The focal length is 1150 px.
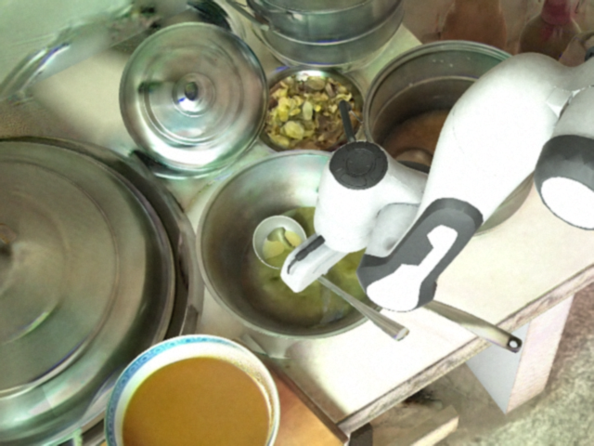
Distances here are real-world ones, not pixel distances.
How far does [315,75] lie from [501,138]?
0.926m

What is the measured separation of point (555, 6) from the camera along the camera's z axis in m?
2.508

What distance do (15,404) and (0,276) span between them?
200 millimetres

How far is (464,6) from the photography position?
247.6 centimetres

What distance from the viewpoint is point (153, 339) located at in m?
1.782

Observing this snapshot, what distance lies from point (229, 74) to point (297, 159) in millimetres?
202

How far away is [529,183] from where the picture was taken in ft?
6.026

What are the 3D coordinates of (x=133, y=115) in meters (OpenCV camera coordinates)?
(-0.274, -0.179, 1.931)

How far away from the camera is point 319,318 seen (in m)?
1.784

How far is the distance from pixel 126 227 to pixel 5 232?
193mm

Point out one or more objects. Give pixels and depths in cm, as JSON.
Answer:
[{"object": "silver steel ladle", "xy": [294, 235], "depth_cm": 186.1}, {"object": "domed steel lid", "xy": [213, 103], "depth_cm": 193.1}]

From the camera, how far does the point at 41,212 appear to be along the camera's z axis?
71.65 inches

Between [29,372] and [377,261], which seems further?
[29,372]

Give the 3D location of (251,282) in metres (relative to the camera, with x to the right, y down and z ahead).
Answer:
(-0.071, 0.093, 1.823)

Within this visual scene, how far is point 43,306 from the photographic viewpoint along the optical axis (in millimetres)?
1738

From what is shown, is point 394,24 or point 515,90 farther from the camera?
point 394,24

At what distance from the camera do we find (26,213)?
1818mm

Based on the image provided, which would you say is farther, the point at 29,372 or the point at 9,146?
the point at 9,146
